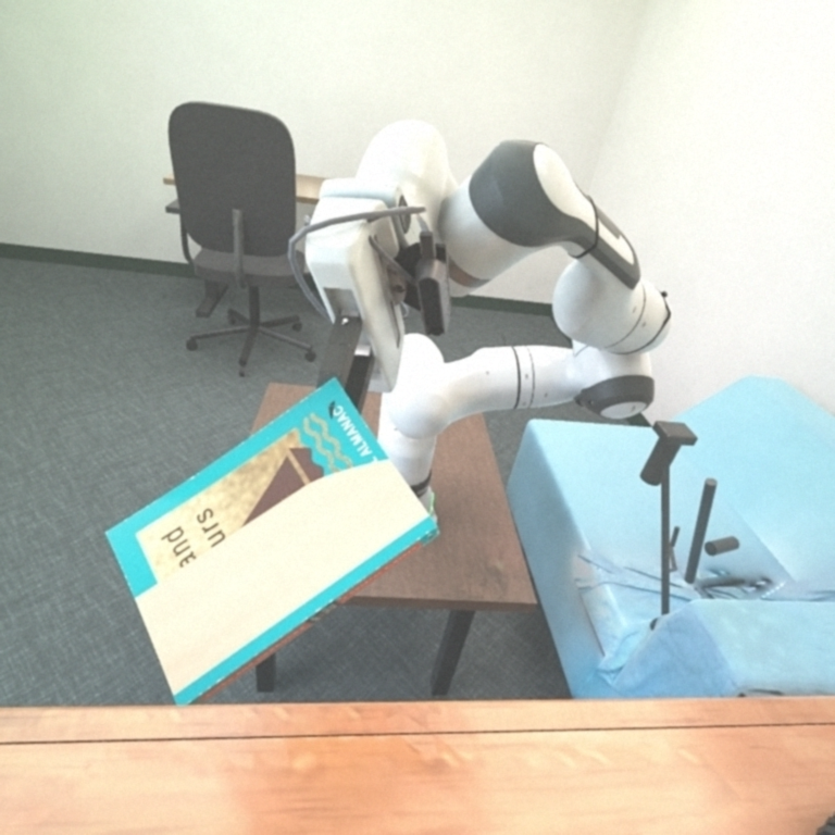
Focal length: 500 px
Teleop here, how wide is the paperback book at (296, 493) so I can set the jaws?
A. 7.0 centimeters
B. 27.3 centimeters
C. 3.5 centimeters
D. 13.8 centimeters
D.
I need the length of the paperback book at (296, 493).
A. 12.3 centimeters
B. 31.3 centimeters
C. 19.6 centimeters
C.
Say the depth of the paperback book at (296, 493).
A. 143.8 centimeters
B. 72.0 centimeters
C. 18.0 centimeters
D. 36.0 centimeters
D.
